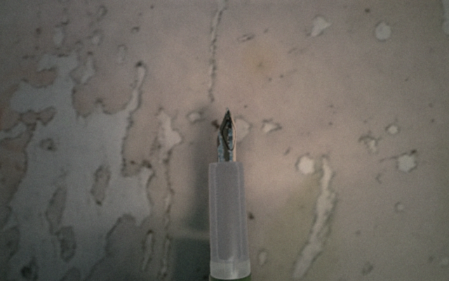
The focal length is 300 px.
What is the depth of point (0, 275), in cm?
9.7
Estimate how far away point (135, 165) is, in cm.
10.2
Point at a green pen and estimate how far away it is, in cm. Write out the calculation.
Position in the image: (230, 258)
Edges: (209, 194), (245, 194)
Span in pixels = 245 - 209 = 36 px
True span ≈ 1.0 cm
Distance = focal length · true span / span in pixels = 300 · 1.0 / 36 = 8.3 cm
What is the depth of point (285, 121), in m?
0.105
